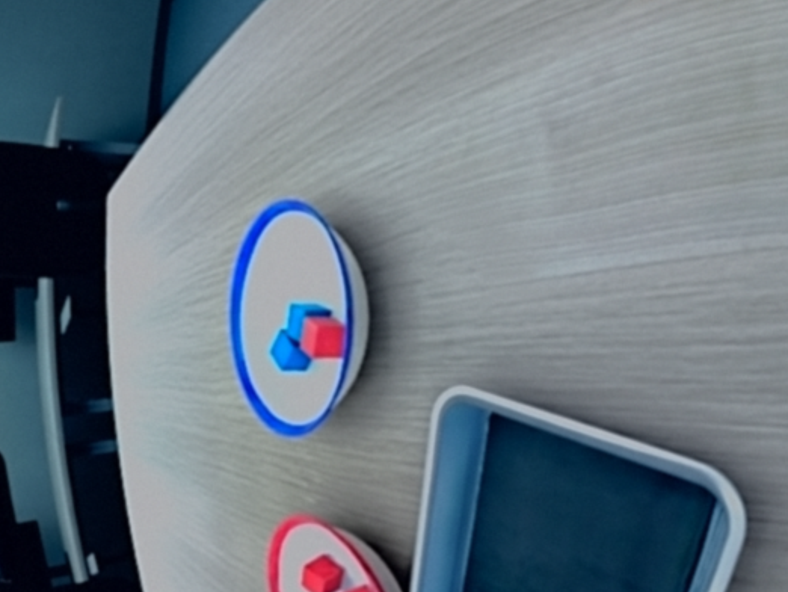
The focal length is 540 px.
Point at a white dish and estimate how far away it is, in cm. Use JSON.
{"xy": [277, 277], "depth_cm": 35.6}
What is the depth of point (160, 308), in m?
0.598
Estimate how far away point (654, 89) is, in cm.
17.5
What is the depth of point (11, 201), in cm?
128.6
